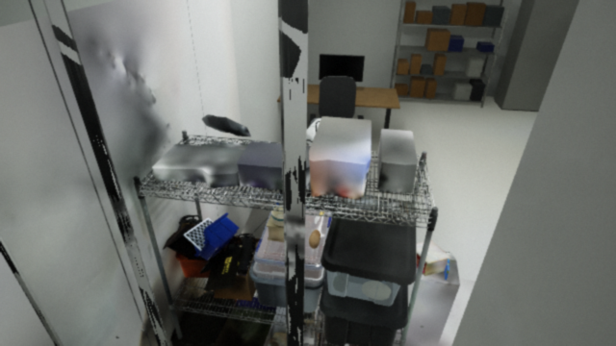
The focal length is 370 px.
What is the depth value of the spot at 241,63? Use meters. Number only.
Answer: 3.23
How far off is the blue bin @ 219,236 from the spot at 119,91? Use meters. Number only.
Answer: 0.94
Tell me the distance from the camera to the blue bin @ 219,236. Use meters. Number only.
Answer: 2.12
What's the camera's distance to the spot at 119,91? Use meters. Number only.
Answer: 1.62
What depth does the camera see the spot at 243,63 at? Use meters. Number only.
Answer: 3.28
